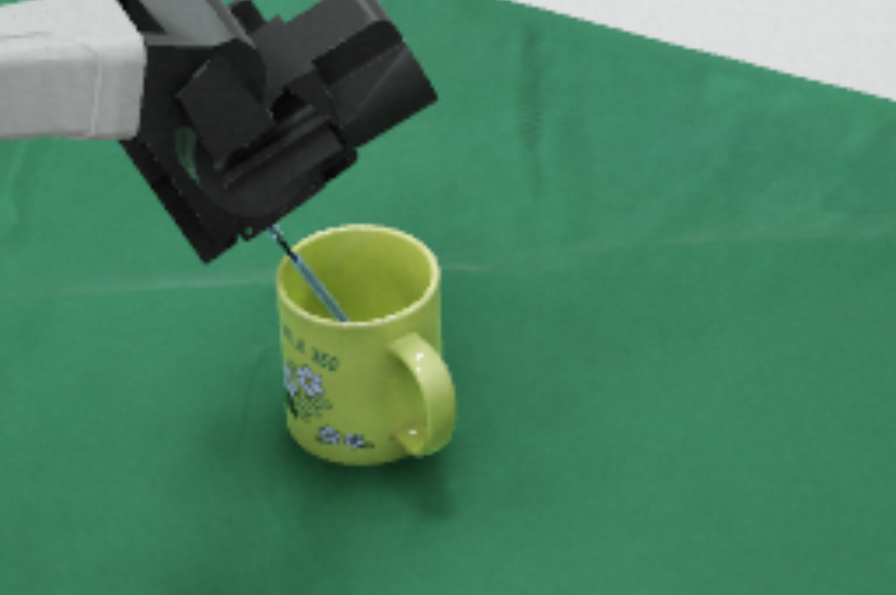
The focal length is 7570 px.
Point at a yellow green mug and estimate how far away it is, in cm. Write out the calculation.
Position in the image: (400, 404)
Endpoints: (349, 227), (378, 464)
Size in the image = √((378 - 349)² + (464 - 227)²) = 239 px
True size ≈ 12.6 cm
Distance = focal length · true size / size in the image = 7570 · 12.6 / 239 = 399.1 cm
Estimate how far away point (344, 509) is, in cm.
394.4
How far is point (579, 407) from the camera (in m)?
3.997
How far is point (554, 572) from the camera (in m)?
3.887
